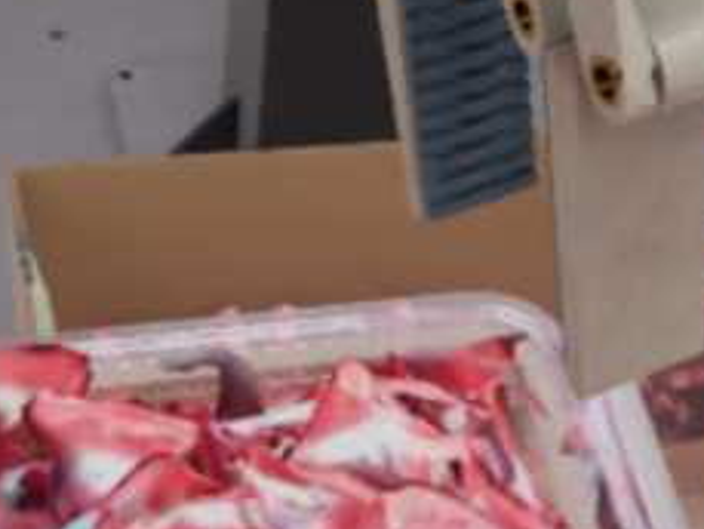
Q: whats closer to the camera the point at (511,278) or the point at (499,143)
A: The point at (499,143)
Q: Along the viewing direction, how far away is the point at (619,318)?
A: Approx. 23.5 centimetres
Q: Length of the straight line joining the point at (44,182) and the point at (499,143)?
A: Approx. 48.6 centimetres
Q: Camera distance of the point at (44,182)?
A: Approx. 73.7 centimetres
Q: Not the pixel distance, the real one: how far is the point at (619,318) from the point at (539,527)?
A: Approx. 9.3 centimetres
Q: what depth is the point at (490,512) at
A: Approx. 31.8 centimetres
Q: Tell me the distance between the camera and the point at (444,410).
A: Approx. 35.3 centimetres
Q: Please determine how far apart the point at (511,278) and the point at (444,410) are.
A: Approx. 46.1 centimetres
